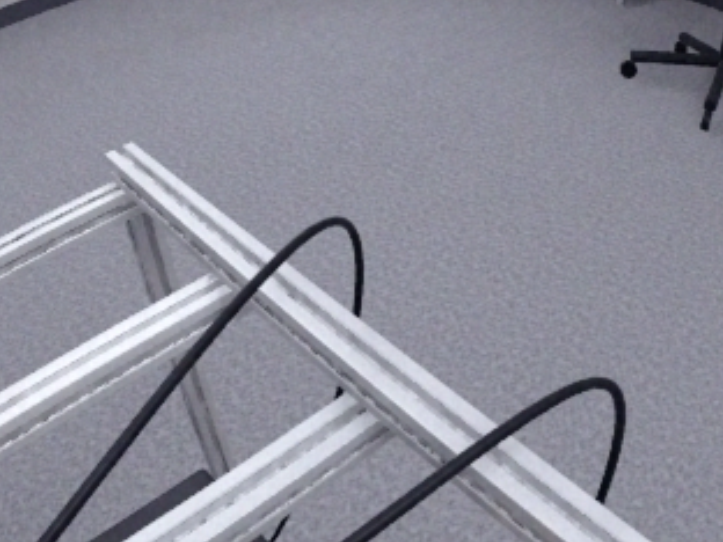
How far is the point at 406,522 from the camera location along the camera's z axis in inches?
34.87

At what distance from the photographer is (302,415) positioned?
1.04 m

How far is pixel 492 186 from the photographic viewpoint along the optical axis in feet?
4.97

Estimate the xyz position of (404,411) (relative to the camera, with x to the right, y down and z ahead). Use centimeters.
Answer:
(1.5, 5.0, 23.9)

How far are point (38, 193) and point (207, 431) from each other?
1295mm

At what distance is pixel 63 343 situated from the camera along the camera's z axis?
46.35 inches

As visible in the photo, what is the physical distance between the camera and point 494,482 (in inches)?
8.38

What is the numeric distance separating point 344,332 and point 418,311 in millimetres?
939

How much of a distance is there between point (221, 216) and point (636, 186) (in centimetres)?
138.5

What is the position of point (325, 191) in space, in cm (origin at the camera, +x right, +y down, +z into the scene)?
(-8.1, -18.0, 152.1)

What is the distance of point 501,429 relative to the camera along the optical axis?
0.584ft

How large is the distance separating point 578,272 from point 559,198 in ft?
0.85

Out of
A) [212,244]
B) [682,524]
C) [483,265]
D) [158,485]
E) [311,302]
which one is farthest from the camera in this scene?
[483,265]

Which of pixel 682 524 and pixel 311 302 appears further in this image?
pixel 682 524

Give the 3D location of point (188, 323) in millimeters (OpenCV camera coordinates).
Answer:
(-82, 24, 313)

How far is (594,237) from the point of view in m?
1.36

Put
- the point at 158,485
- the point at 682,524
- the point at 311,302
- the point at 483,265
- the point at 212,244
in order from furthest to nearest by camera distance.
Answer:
the point at 483,265, the point at 158,485, the point at 682,524, the point at 212,244, the point at 311,302

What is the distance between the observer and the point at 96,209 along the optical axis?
0.39 metres

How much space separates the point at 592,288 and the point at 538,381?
0.27 metres

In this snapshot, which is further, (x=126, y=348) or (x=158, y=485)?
(x=158, y=485)

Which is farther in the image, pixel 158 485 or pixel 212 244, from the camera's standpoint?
pixel 158 485

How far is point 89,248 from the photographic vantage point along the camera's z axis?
1.40m

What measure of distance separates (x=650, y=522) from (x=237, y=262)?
2.635ft
